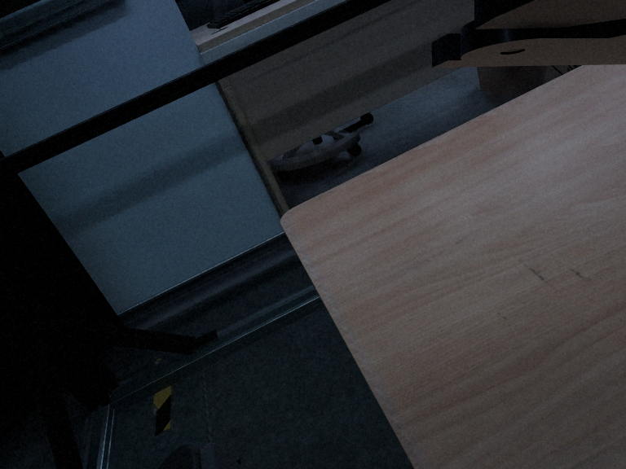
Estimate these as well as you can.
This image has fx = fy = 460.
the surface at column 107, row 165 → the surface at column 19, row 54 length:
0.4m
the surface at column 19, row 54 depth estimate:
1.2m
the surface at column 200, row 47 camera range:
1.3m
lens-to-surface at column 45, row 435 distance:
1.3m
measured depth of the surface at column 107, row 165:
1.4m
